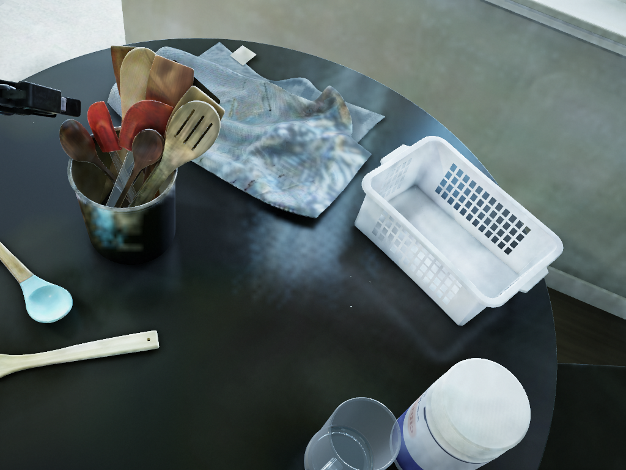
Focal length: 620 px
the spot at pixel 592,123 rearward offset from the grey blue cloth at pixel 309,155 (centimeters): 37.8
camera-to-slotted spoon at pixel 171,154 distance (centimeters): 82.4
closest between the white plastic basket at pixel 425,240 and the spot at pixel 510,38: white plastic basket at pixel 425,240
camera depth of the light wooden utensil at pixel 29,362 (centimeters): 82.4
